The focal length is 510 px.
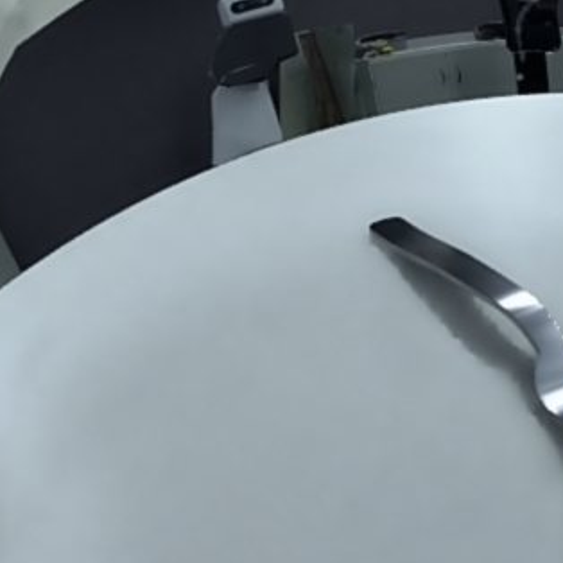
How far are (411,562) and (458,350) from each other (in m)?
0.067

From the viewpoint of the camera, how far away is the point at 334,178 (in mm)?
336

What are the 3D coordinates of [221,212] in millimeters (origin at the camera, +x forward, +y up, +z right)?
(342, 47, -41)

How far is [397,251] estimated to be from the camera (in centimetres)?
20.3

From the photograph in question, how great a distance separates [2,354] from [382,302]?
21.8cm

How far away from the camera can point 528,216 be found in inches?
8.04

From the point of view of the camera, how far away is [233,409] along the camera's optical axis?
0.142 meters

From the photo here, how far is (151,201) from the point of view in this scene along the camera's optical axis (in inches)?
18.55

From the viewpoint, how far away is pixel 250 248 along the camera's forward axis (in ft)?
0.846

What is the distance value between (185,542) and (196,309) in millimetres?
119

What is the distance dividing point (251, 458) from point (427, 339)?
61 mm

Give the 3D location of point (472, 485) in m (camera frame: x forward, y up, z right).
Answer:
(0.092, -0.041, 0.039)

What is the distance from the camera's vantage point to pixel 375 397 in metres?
0.127

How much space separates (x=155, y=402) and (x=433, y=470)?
0.096 metres

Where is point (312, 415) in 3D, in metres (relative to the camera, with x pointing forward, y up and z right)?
(0.128, -0.035, 0.008)

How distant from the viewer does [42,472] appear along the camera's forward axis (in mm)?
148

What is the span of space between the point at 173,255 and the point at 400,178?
13.9cm

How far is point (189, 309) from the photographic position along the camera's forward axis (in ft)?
0.706
